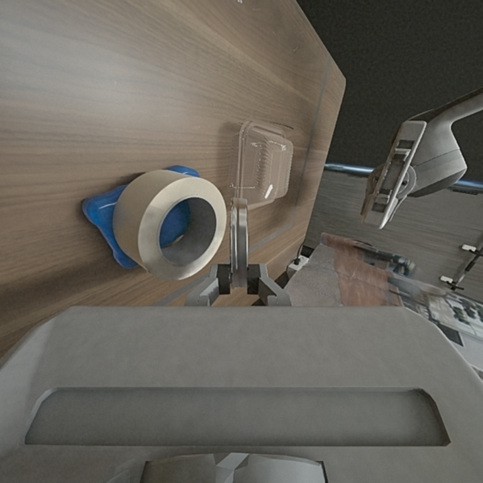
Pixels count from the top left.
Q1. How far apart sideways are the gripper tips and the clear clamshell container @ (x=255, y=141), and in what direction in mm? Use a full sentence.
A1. The TCP must translate sideways to align with the clear clamshell container @ (x=255, y=141), by 22 mm to the right.

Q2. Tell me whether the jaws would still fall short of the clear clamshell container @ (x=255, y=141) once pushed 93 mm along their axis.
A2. yes

